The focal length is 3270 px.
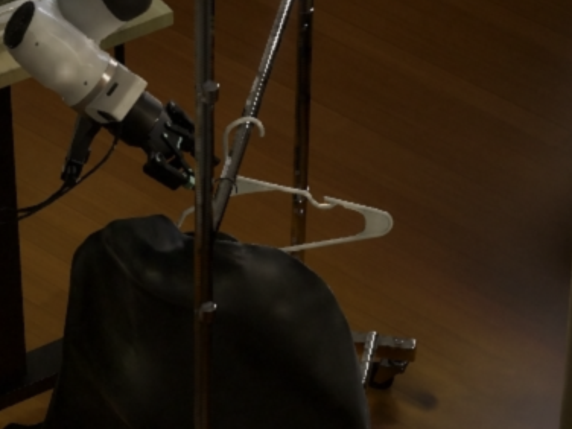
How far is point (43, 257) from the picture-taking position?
554.8 cm

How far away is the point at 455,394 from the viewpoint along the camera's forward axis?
5.271 m

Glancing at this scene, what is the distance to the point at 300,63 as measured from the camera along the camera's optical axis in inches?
191.56

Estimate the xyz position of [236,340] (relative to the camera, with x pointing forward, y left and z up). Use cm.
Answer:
(441.4, 6.7, -16.9)

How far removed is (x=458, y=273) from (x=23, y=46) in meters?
1.377

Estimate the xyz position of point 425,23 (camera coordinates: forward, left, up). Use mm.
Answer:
(6093, -259, 355)

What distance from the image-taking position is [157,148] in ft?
14.494

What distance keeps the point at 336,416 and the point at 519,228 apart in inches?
48.71

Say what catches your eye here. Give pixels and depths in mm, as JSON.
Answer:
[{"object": "clothes rack", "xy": [204, 231], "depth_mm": 4183}, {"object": "white coat hanger", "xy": [382, 224], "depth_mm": 4578}]

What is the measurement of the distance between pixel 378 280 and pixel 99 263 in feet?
3.722

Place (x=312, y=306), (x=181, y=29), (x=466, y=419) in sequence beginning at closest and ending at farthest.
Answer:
1. (x=312, y=306)
2. (x=466, y=419)
3. (x=181, y=29)

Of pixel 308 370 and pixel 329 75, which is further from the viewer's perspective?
pixel 329 75

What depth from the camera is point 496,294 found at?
5.471 m

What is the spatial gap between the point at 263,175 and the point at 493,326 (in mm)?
559

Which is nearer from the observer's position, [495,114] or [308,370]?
[308,370]

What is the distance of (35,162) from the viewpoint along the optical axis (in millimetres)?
5759

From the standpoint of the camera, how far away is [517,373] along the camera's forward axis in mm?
5312

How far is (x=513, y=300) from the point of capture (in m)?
5.458
